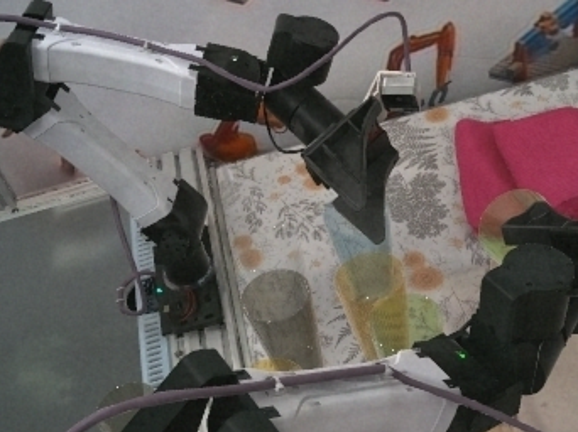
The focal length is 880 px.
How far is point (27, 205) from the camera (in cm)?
144.5
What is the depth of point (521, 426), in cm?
66.2
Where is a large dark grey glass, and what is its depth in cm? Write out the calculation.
Pixel: (291, 329)
Opposite edges: (252, 328), (315, 315)
Span in pixels = √((315 - 252)² + (328 - 315)²) = 64 px
Physical span ≈ 7.6 cm
Depth = focal length · physical span / span in pixels = 880 · 7.6 / 64 = 104.5 cm
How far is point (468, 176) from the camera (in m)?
1.298
